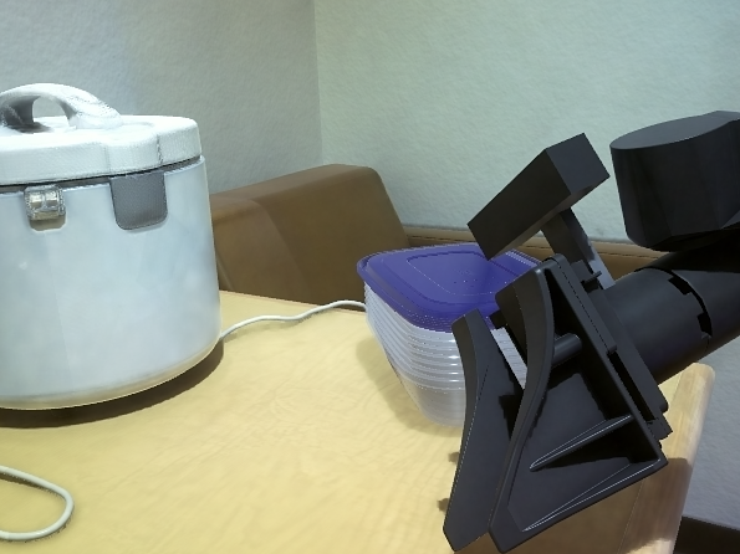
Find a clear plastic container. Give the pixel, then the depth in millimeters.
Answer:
(407,329), 557 millimeters

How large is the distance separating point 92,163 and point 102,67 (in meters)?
0.680

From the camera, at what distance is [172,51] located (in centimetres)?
128.5

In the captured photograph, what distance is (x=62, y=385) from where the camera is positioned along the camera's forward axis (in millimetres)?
588

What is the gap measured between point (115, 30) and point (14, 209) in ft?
2.388

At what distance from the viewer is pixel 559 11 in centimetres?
140.8

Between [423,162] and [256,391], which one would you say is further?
[423,162]

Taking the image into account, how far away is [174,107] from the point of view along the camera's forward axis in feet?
4.279

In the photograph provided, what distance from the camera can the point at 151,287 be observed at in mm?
608

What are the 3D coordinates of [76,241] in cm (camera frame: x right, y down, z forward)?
(-22.8, -2.8, 56.3)

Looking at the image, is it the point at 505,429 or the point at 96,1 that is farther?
the point at 96,1

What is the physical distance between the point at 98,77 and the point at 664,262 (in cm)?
100.6

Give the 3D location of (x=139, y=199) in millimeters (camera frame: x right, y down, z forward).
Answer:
(-185, -62, 584)

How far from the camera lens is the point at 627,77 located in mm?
1380

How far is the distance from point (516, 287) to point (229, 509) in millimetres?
269

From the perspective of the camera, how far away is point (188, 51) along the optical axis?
1.321m

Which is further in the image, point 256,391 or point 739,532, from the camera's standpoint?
point 739,532

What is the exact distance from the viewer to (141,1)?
121.2 centimetres

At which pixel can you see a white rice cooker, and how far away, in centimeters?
[16,324], 56.9 centimeters
